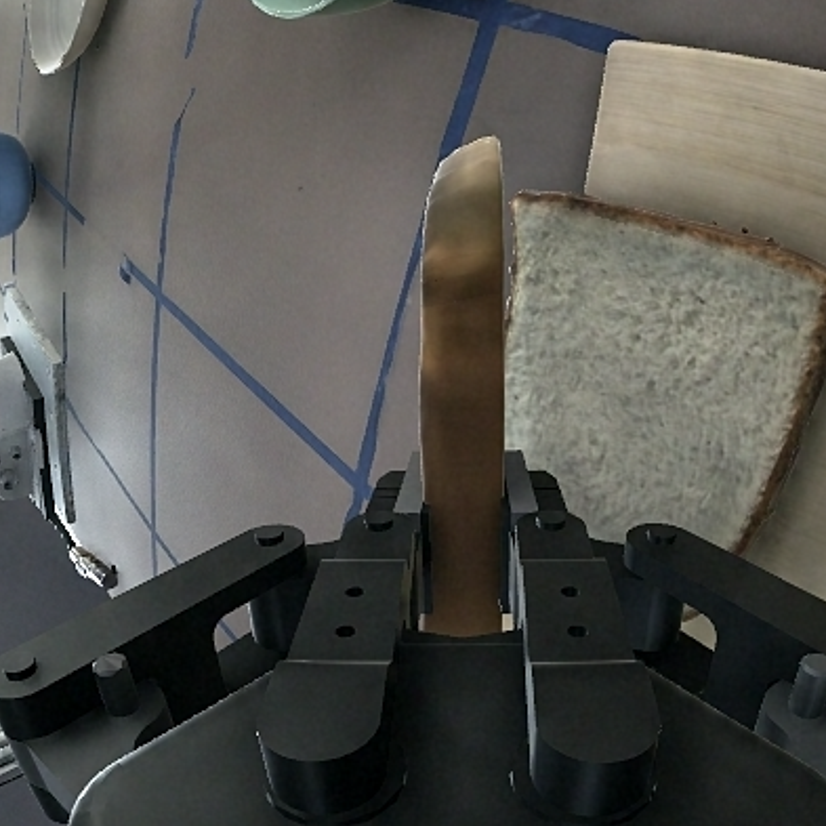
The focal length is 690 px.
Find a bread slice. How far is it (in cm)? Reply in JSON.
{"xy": [455, 494], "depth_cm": 12.7}
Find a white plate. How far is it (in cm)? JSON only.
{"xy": [72, 7], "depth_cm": 47.5}
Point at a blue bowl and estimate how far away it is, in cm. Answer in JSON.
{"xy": [11, 200], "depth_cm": 60.3}
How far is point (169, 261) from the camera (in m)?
0.447
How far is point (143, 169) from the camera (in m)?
0.445
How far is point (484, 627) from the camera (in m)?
0.136
